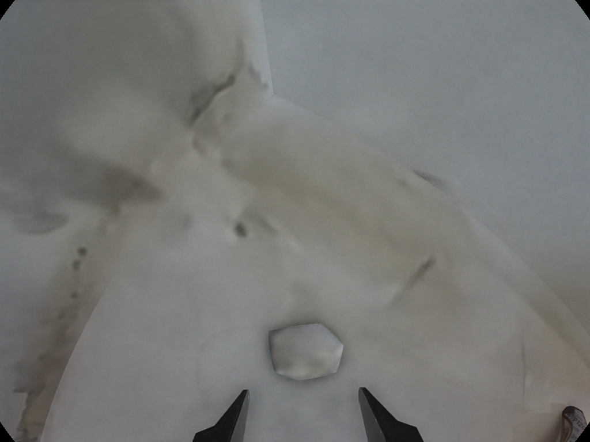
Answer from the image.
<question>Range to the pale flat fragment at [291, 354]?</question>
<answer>10.7 cm</answer>
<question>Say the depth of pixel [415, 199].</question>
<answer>13.6 cm</answer>
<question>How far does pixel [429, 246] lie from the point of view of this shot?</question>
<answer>12.7 cm</answer>
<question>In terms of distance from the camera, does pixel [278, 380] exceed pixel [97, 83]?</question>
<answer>Yes</answer>
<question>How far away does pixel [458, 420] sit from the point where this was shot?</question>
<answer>9.4 cm</answer>
